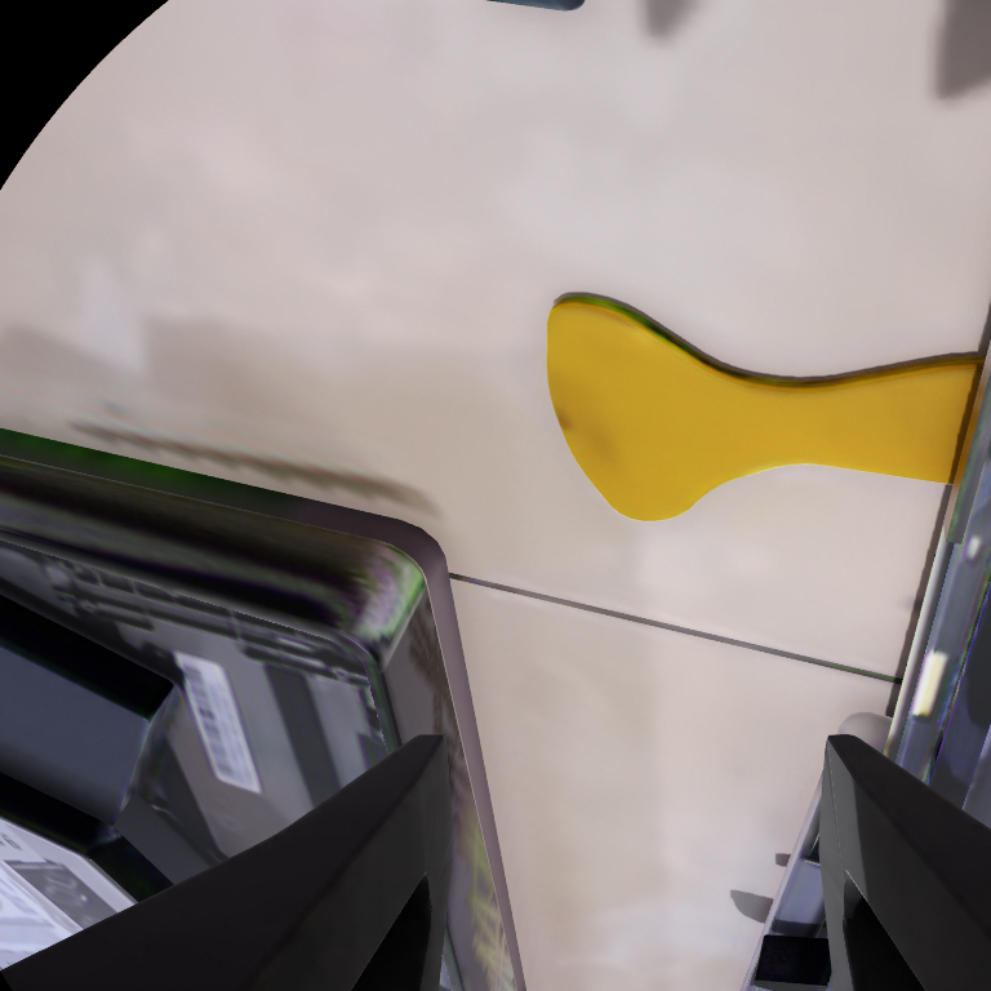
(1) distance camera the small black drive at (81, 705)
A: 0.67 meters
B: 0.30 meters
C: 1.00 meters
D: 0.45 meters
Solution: B: 0.30 meters
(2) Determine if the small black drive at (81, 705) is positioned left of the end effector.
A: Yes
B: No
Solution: A: Yes
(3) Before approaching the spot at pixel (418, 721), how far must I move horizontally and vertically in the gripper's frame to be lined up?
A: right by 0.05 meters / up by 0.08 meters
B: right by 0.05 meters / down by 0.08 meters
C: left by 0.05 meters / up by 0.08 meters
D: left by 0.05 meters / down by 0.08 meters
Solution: D: left by 0.05 meters / down by 0.08 meters
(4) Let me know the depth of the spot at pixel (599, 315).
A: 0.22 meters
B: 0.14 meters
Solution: A: 0.22 meters
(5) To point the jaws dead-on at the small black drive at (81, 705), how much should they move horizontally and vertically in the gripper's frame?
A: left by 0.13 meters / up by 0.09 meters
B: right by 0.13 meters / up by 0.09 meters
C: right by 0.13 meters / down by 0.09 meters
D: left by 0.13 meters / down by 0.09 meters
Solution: D: left by 0.13 meters / down by 0.09 meters
